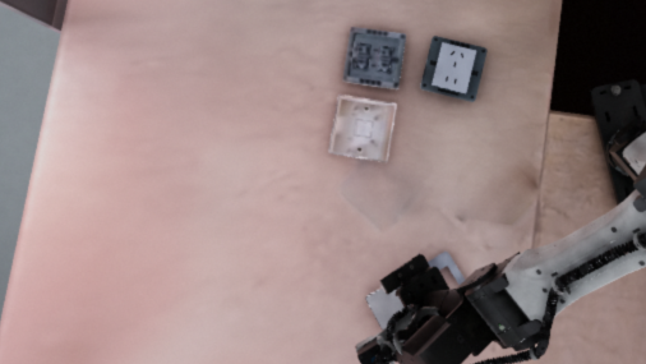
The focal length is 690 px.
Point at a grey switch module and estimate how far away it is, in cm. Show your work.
Position in the image: (383, 68)
Opposite edges: (370, 85), (378, 30)
Span in the image = √((378 − 370)² + (85 − 30)²) = 56 px
Physical span ≈ 8.2 cm
Distance = focal length × physical span / span in the image = 690 × 8.2 / 56 = 101.0 cm
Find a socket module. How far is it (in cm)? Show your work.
Position in the image: (443, 72)
Opposite edges: (426, 61), (481, 75)
Span in the image = √((481 − 426)² + (75 − 61)²) = 57 px
Physical span ≈ 8.1 cm
Distance = focal length × physical span / span in the image = 690 × 8.1 / 57 = 98.1 cm
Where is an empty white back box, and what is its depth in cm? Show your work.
Position in the image: (370, 138)
Opposite edges: (357, 158), (367, 98)
Span in the image = √((367 − 357)² + (158 − 98)²) = 61 px
Physical span ≈ 8.9 cm
Distance = focal length × physical span / span in the image = 690 × 8.9 / 61 = 100.7 cm
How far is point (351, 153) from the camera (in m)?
1.010
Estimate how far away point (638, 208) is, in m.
0.574
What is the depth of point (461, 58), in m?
0.991
